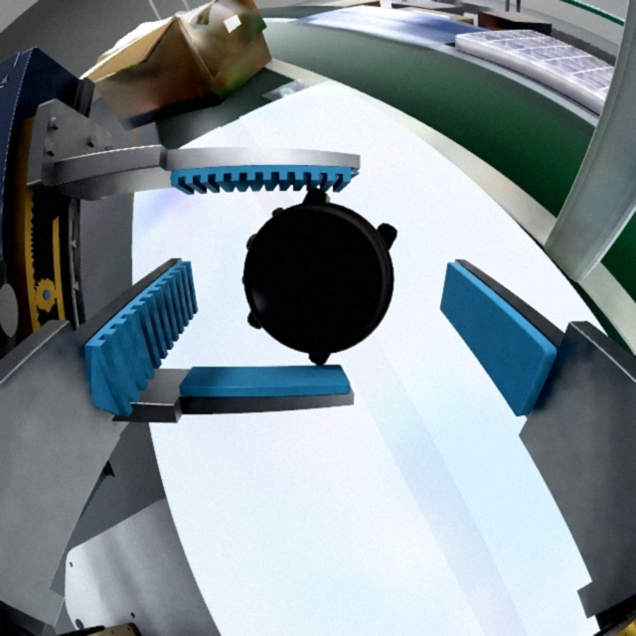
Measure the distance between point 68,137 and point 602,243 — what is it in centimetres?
27.0

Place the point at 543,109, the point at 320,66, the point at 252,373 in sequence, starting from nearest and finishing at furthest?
the point at 252,373 → the point at 543,109 → the point at 320,66

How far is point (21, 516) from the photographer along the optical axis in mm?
22

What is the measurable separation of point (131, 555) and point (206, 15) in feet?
2.95

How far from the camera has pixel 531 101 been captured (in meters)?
0.30

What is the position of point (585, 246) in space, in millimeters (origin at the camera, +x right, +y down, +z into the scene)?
(181, -48, 155)

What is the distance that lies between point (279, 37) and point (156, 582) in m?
1.33

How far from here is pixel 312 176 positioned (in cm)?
7.3

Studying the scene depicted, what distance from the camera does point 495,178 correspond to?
241 mm

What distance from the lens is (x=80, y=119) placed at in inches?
2.53

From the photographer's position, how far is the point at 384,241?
8.3cm

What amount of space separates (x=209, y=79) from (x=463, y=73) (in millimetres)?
421

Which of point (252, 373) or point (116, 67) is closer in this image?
point (252, 373)

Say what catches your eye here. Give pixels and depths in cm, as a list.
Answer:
- brown cardboard box (212, 61): 37.8 cm
- black watch case (295, 281): 8.7 cm
- white compartment tray (516, 52): 32.1 cm

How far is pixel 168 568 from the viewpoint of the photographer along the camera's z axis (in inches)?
13.95

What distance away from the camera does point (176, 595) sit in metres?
0.33

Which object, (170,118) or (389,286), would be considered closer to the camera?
(389,286)

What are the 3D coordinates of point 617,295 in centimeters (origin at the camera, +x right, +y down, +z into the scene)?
(23.5, -1.8, 16.7)
